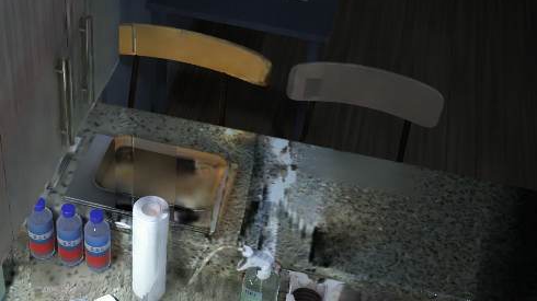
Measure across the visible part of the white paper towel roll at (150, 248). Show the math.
Actual span ≈ 7.6 cm
Edge pixels: (132, 248), (167, 248)
Span in pixels = 167 - 132 = 35 px
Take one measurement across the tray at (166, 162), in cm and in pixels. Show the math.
Actual span ≈ 29.7 cm
Edge pixels: (102, 158), (220, 186)
Span in pixels = √((220 - 102)² + (186 - 158)²) = 121 px
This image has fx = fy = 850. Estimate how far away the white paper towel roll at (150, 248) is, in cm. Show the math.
Depth = focal length · actual span / span in pixels = 850 · 7.6 / 35 = 184.6 cm
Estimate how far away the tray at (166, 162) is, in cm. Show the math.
Depth = focal length · actual span / span in pixels = 850 · 29.7 / 121 = 208.6 cm
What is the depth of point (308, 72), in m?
2.35
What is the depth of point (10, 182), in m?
1.25
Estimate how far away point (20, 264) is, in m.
2.02
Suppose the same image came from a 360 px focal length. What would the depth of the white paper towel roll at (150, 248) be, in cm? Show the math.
Depth = focal length · actual span / span in pixels = 360 · 7.6 / 35 = 78.2 cm
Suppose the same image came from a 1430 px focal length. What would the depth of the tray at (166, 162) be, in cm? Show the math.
Depth = focal length · actual span / span in pixels = 1430 · 29.7 / 121 = 351.0 cm
